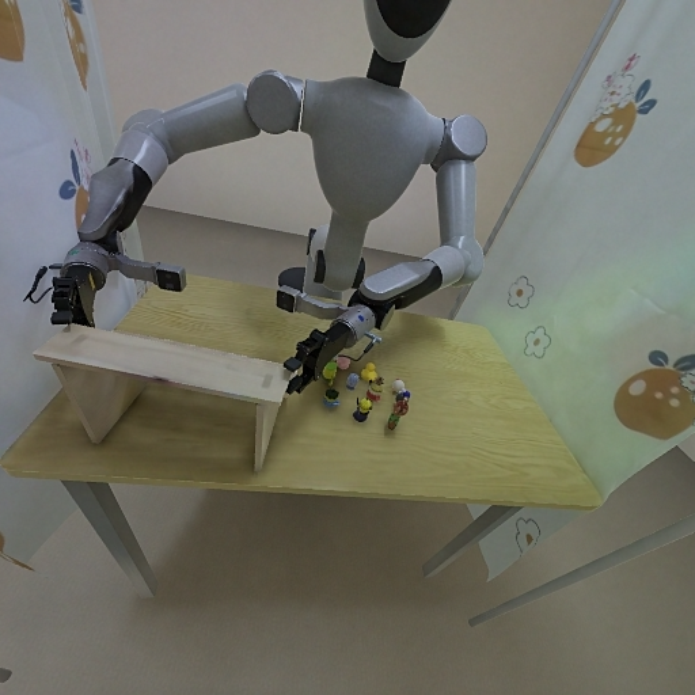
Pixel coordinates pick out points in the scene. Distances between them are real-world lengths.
Input: Based on this photo, what's the distance between the spot at pixel (564, 600) and the spot at pixel (536, 452)? Use a full sentence.
Output: In the real scene, the spot at pixel (564, 600) and the spot at pixel (536, 452) are separated by 94.2 centimeters, point to point.
Input: If I'm looking through this camera, how far away is the spot at pixel (190, 566)? Use a full sentence.
Output: The distance between the lens and the spot at pixel (190, 566) is 96.1 centimeters.
Input: depth from camera for the spot at pixel (137, 622)
Use a full sentence.
Output: The estimated depth of the spot at pixel (137, 622) from the camera is 84.3 centimeters.
Input: Estimate the real-world distance between the spot at pixel (137, 622) and the spot at pixel (190, 566). Use a full sentence.
Output: The distance separating the spot at pixel (137, 622) and the spot at pixel (190, 566) is roughly 16.1 centimeters.
Input: Please tell me the depth of the spot at pixel (536, 452) as seen from the camera. Use a full sentence.
Output: Seen from the camera, the spot at pixel (536, 452) lies at a depth of 65.5 centimeters.
Input: Distance of the spot at pixel (269, 352) relative to the spot at pixel (147, 137)? Use a full sentence.
Output: Between the spot at pixel (147, 137) and the spot at pixel (269, 352), the distance is 51.8 centimeters.
Input: Estimate the extra distance from the camera to the spot at pixel (564, 600) compared with the spot at pixel (147, 137). Use a full sentence.
Output: The depth of the spot at pixel (564, 600) minus the depth of the spot at pixel (147, 137) comes out to 48.4 centimeters.
